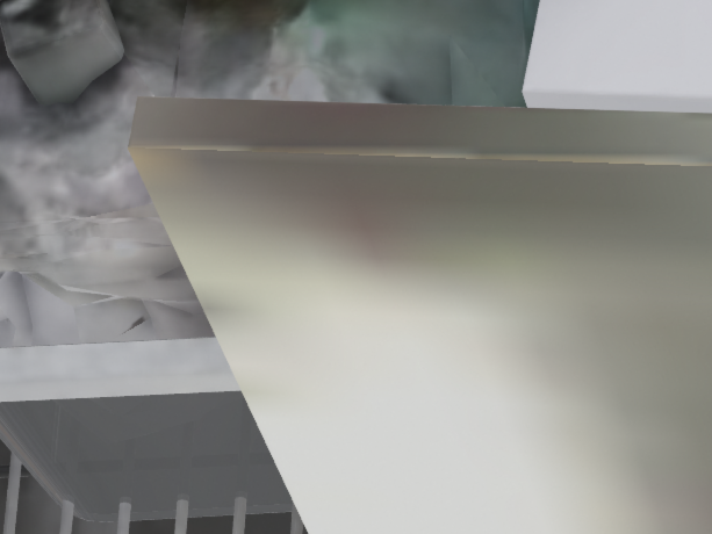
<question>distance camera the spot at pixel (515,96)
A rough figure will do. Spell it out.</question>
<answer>one hundred fifty-seven centimetres</answer>
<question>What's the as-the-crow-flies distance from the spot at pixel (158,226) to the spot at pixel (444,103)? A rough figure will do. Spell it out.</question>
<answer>ten centimetres</answer>
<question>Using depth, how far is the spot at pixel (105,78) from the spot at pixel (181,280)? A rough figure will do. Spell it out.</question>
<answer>seven centimetres</answer>
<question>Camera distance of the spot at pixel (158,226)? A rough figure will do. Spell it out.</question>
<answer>one hundred fifty-six centimetres</answer>
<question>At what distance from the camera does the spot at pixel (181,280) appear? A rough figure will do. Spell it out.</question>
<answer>one hundred fifty-seven centimetres</answer>
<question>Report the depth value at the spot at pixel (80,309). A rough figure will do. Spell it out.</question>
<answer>one hundred fifty-nine centimetres</answer>
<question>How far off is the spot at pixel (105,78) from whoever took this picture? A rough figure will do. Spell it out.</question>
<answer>one hundred fifty-nine centimetres</answer>
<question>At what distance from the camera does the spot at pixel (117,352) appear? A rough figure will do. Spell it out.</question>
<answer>one hundred fifty-three centimetres</answer>
